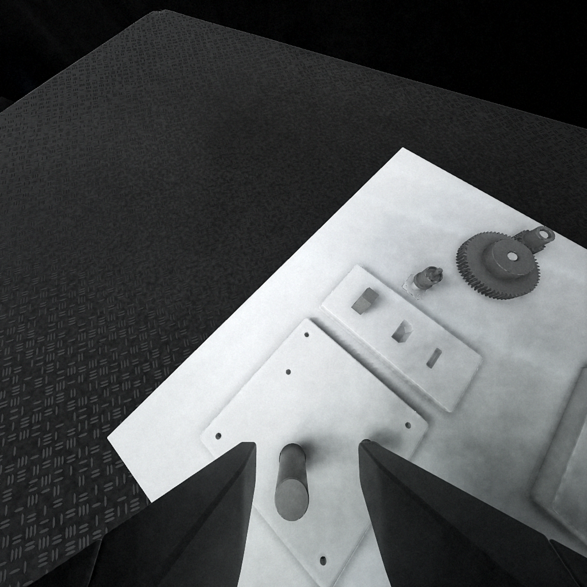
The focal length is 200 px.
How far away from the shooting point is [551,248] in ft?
0.63

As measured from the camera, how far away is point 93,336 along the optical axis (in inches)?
6.83

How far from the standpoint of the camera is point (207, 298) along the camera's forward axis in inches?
7.24

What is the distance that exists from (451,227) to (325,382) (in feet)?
0.62

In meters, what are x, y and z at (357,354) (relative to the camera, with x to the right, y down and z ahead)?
(0.051, 0.048, 0.161)

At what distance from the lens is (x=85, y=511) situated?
0.14 m

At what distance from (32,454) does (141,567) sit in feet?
0.76

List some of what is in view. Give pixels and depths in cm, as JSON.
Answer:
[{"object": "small grey block", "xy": [371, 295], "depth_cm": 15.1}, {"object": "grey stepped cylinder", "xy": [427, 276], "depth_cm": 15.5}, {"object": "small grey gear", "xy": [536, 241], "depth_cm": 17.4}, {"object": "grey round disc", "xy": [492, 250], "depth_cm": 16.8}, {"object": "grey peg", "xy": [287, 501], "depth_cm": 9.3}]

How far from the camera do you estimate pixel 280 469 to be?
0.358ft

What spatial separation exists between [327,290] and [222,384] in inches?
4.43

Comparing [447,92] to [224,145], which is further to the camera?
[447,92]

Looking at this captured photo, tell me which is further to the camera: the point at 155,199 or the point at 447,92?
the point at 447,92

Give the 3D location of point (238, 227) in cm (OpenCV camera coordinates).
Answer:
(-5.6, -6.7, 20.8)

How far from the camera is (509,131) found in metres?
0.25

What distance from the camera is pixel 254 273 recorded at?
0.19 metres

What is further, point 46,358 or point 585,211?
point 585,211

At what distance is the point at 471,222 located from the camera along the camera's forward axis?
20.1 cm

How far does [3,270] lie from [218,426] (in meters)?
0.26
